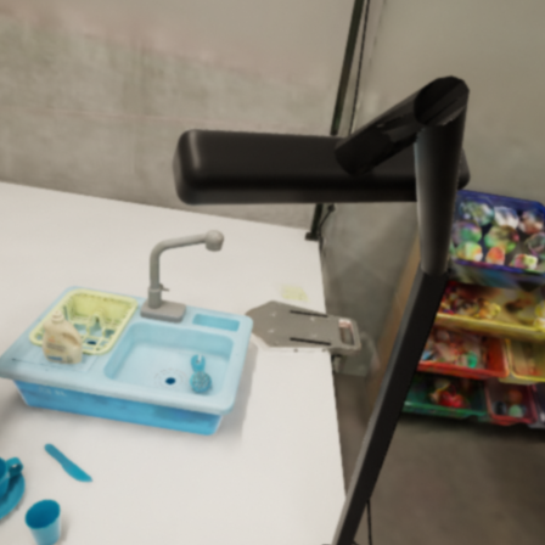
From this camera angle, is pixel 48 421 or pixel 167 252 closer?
pixel 48 421

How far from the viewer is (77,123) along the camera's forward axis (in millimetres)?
1488

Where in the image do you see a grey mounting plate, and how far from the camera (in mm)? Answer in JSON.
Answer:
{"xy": [284, 330], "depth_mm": 1046}

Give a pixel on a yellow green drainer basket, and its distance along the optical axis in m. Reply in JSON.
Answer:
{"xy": [108, 304], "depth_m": 0.904}

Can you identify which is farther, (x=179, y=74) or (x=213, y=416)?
(x=179, y=74)

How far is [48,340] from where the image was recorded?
72.0 cm

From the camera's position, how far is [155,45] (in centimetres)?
136.6

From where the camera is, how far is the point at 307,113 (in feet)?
4.689

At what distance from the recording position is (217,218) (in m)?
1.594

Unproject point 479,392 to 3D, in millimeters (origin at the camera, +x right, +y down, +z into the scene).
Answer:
(769, 447, 1635)

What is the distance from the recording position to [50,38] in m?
1.375

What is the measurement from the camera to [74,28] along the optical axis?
1.358 meters

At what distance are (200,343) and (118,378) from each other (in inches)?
6.44

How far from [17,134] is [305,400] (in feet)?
4.253

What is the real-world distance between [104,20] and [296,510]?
53.93 inches

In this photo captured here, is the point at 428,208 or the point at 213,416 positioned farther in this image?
the point at 213,416

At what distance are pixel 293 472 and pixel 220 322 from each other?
330 mm

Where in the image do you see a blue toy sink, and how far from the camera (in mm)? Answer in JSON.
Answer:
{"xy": [129, 370], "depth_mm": 837}

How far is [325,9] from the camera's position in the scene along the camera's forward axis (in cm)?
129.3

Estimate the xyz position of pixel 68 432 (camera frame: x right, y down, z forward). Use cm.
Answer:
(-33.9, 26.9, 75.3)
